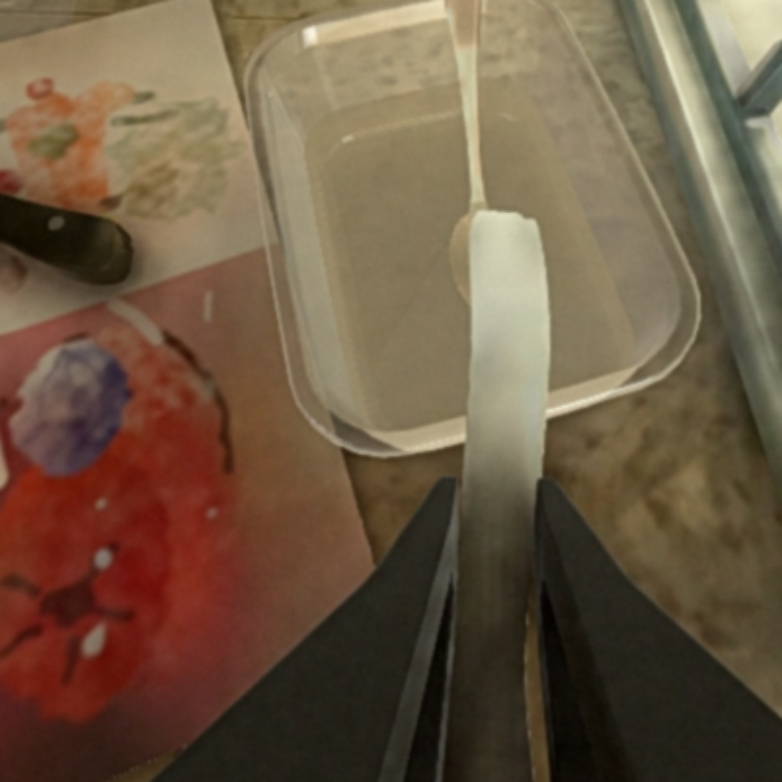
From the fingertips, how would one move along the gripper's axes to arrive at the black-handled knife, in cm? Leave out the unit. Positive means left and up and forward.
16.5, 0.3, 12.5
